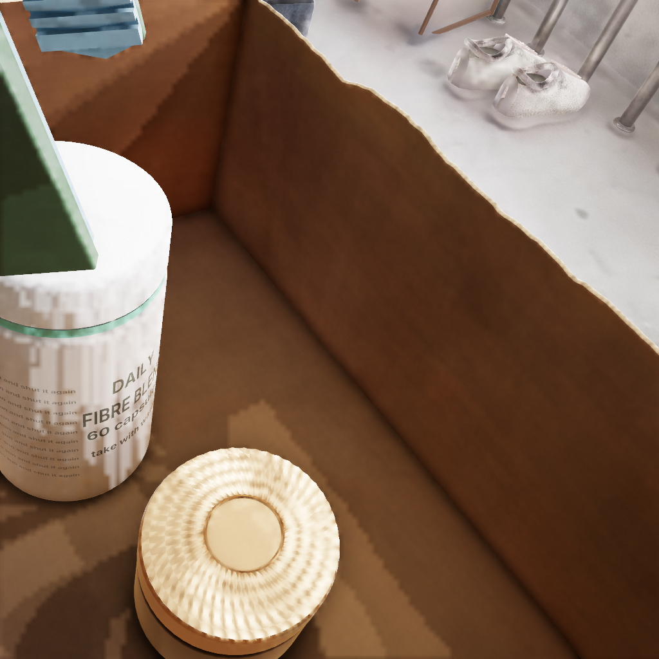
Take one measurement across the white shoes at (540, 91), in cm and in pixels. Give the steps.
Physical span ≈ 10.1 cm
Endpoints: (538, 63), (542, 115)
Span in the image = √((542 - 538)² + (115 - 63)²) = 52 px
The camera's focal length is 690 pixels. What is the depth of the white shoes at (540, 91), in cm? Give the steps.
Distance = focal length · physical span / span in the image = 690 · 10.1 / 52 = 134.0 cm
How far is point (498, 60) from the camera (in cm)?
138.8
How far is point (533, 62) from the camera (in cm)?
145.2
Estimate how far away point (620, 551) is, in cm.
20.4
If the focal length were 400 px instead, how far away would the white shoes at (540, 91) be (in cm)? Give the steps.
Distance = focal length · physical span / span in the image = 400 · 10.1 / 52 = 77.7 cm
